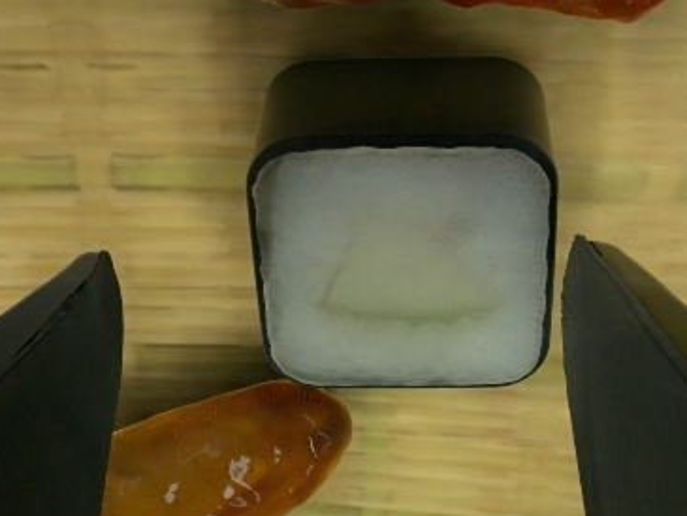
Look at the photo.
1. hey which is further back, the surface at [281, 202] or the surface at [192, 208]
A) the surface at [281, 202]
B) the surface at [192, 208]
B)
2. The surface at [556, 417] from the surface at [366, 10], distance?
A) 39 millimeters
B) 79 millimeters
B)
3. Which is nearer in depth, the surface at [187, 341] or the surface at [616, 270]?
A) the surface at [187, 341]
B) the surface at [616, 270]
B)
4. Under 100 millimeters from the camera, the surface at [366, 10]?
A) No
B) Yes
A)
